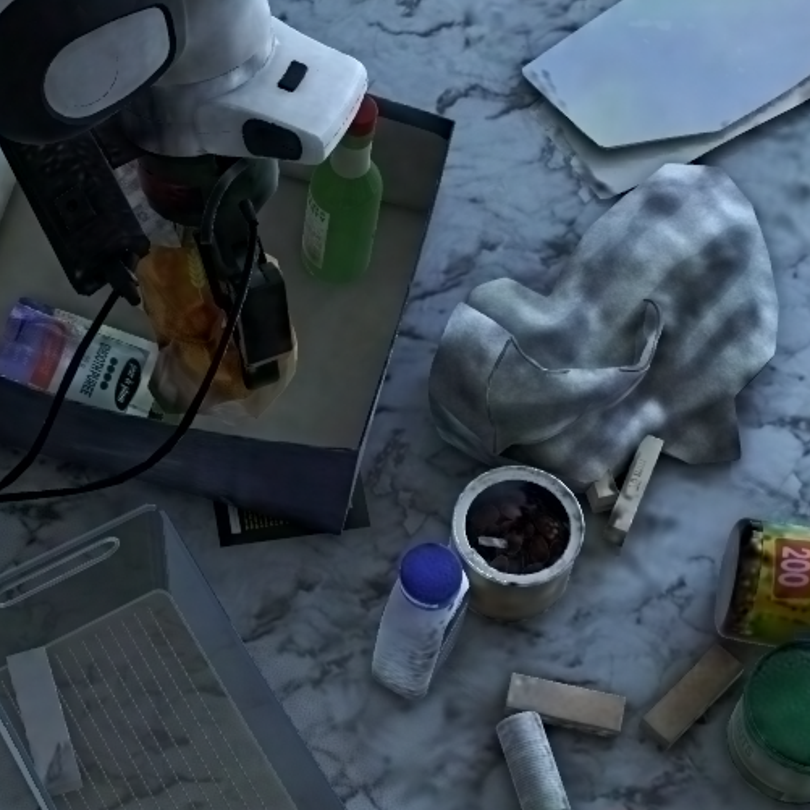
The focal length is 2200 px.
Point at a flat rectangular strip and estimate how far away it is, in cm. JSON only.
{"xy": [33, 676], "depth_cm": 142.0}
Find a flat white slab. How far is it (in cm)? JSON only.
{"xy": [687, 65], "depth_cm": 163.6}
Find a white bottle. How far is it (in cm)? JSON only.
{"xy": [403, 660], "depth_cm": 137.4}
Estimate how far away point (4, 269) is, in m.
1.552
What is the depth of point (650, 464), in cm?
148.4
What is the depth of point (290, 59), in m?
1.114
